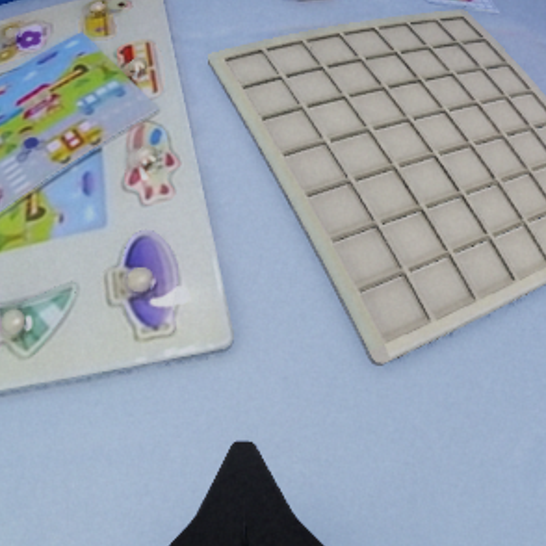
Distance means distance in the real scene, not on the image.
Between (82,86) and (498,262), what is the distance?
10.47 inches

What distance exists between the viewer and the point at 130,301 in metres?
0.222

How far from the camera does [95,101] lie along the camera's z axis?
0.273 metres

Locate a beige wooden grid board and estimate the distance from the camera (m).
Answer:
[409, 199], 0.259 m

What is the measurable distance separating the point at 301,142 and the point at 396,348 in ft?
0.414

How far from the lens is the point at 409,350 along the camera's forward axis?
0.220 m

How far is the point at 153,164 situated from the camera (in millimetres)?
253

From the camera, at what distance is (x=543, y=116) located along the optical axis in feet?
0.989

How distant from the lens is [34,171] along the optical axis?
24.9cm

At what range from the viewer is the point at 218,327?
0.718ft

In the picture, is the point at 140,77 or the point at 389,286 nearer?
the point at 389,286

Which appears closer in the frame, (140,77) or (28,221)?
(28,221)

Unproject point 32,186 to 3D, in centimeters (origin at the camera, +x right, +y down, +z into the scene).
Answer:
(-13.1, -4.9, 24.5)

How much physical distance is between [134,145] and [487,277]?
0.666 feet

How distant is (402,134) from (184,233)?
0.465ft

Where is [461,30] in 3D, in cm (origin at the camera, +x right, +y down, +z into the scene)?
(14.8, -19.0, 33.5)

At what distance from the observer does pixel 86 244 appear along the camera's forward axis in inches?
9.17
